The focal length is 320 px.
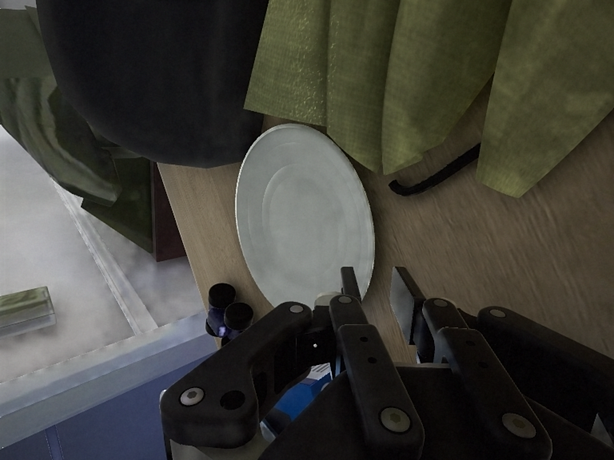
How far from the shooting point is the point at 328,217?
0.25 m

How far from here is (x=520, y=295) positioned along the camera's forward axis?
0.16 meters

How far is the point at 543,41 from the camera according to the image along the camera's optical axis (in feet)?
0.34

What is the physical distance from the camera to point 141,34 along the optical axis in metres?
0.21

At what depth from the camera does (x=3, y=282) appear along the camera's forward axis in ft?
2.96

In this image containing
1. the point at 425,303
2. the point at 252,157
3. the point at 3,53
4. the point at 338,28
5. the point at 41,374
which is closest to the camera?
the point at 425,303

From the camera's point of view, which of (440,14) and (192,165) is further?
(192,165)

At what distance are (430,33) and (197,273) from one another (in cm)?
42.4

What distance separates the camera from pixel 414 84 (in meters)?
0.14

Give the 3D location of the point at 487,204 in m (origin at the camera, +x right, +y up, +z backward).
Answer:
(0.094, 0.014, -0.166)

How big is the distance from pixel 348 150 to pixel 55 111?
423 mm

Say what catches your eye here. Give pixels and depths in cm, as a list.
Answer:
- black cord (463, 162): 16.5 cm

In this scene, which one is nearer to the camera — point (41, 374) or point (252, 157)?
point (252, 157)

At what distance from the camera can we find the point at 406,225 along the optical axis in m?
0.20

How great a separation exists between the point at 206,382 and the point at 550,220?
0.526ft

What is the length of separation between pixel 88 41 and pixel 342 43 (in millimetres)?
183

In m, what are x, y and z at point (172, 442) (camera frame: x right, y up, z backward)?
(-0.032, -0.050, -0.075)

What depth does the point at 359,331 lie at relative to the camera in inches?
3.76
